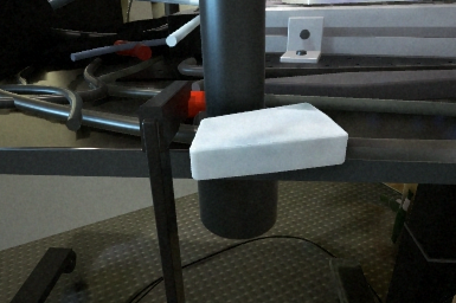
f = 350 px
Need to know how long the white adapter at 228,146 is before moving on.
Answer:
2.6 inches
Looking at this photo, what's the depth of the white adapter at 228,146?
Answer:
5.5 inches
